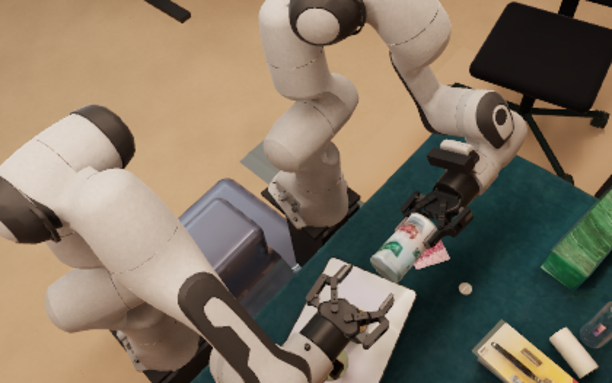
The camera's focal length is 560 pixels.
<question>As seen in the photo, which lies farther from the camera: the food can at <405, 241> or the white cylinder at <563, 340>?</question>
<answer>the white cylinder</answer>
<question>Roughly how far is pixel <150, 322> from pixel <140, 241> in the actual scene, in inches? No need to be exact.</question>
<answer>18 in</answer>
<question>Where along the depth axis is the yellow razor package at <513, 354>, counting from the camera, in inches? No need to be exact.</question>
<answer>45 in</answer>
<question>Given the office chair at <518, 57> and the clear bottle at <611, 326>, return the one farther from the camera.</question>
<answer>the office chair</answer>
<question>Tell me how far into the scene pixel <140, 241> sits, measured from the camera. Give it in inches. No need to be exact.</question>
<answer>27 in</answer>
